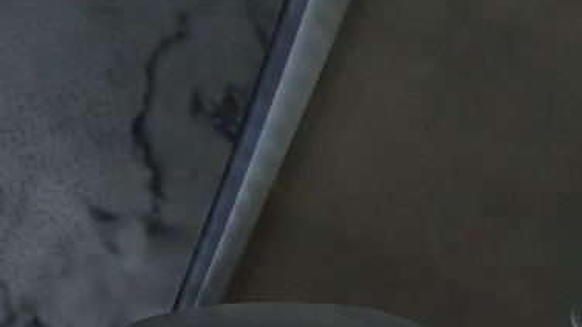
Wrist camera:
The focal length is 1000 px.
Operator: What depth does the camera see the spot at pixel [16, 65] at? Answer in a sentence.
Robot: It's 34.5 cm away.
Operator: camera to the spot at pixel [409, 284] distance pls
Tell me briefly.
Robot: Maybe 33.3 cm.
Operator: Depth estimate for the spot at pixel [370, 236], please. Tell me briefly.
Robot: Maybe 33.3 cm.
